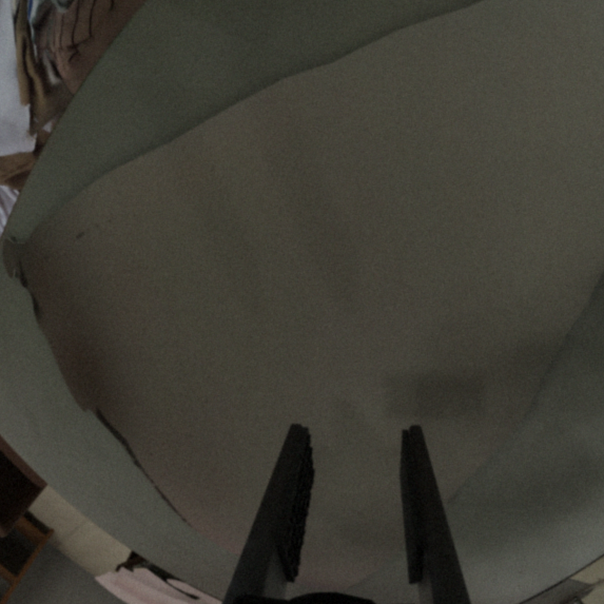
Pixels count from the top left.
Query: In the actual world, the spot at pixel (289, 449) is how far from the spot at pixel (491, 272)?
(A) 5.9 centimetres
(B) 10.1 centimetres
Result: B
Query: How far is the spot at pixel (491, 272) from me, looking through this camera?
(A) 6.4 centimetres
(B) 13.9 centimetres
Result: B
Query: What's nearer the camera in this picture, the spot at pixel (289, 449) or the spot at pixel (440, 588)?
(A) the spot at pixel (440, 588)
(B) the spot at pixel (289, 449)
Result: A
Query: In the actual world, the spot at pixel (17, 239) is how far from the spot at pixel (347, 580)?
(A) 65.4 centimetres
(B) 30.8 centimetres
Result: B
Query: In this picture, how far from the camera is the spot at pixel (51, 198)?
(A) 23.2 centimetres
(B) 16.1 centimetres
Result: B
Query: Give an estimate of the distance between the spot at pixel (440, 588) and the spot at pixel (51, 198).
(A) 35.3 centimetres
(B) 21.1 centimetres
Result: B
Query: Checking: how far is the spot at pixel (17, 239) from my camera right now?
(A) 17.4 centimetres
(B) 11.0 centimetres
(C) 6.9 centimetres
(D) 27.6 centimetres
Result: A
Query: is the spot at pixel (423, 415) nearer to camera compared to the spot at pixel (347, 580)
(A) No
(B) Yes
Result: B
